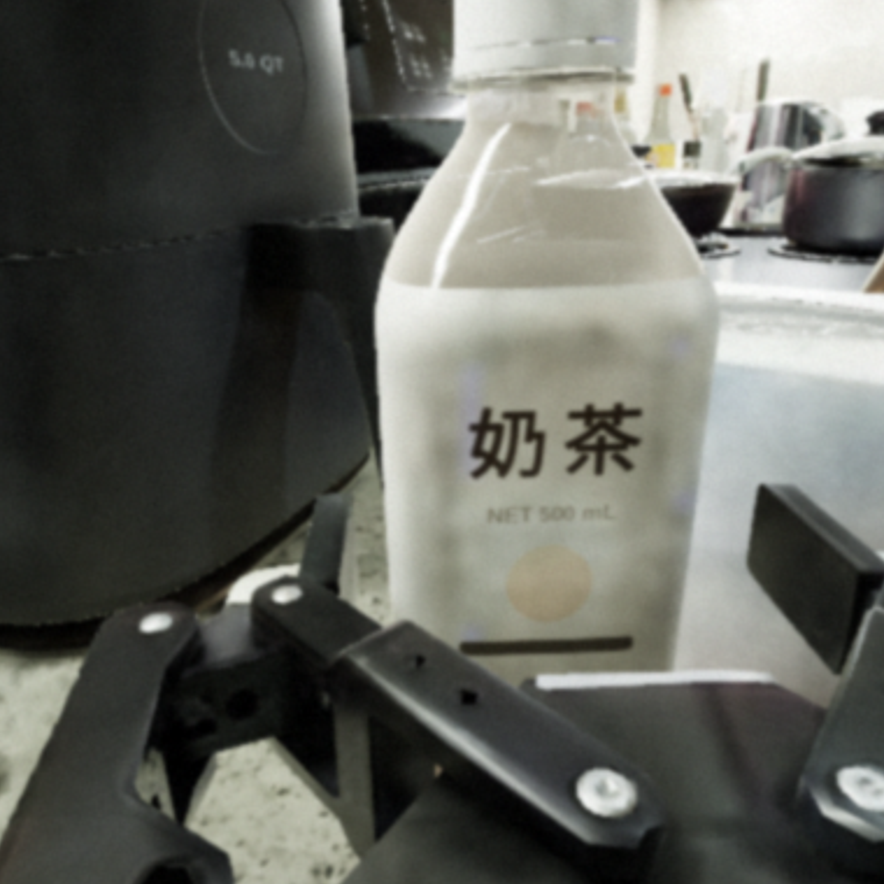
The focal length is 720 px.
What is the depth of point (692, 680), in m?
0.096
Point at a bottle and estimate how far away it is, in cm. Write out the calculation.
Position in the image: (561, 522)
Opposite edges: (379, 385), (714, 369)
Size in pixels = √((714 - 379)² + (385 - 369)²) = 335 px
True size ≈ 5.4 cm
Distance = focal length × true size / size in pixels = 720 × 5.4 / 335 = 11.6 cm
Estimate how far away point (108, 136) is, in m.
0.237
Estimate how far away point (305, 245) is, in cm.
28.9
